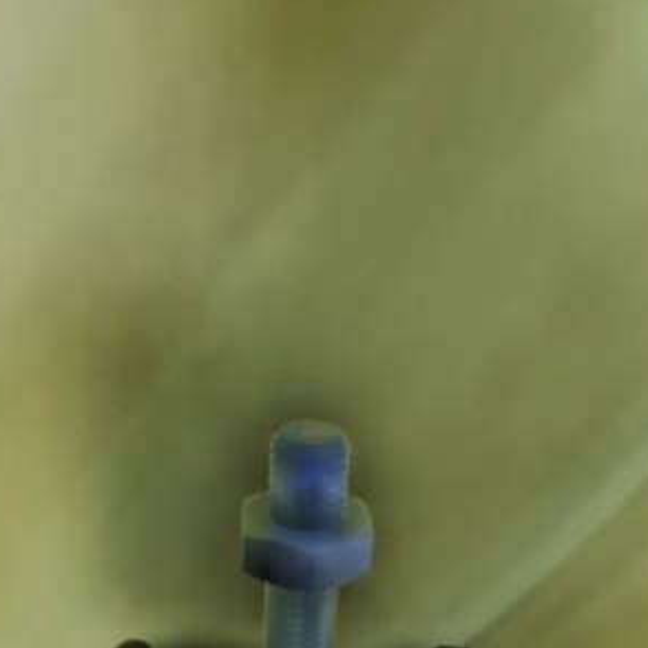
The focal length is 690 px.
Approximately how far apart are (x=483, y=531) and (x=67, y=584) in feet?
0.263

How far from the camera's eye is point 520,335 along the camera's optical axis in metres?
0.108

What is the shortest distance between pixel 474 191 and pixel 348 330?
2.9 centimetres

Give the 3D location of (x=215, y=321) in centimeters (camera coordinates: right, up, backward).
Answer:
(-1.7, 0.0, -10.6)

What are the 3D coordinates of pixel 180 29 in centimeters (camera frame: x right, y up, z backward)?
(-2.0, 4.2, -9.1)

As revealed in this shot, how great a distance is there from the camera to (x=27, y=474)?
0.114 m

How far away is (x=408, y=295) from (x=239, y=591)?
6.5 centimetres

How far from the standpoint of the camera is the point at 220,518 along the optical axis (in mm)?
118

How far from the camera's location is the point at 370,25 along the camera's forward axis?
91 mm

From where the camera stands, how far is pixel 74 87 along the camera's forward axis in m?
0.093

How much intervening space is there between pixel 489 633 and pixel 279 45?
117 millimetres

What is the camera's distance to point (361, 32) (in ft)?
0.301

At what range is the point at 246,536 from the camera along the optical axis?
92 mm

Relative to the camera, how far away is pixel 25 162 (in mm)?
96

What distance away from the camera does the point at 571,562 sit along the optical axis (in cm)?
12.4

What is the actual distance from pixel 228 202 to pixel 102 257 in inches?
0.85

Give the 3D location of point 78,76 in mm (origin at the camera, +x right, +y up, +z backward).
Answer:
(-36, 36, -92)

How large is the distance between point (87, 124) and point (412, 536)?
0.290 ft
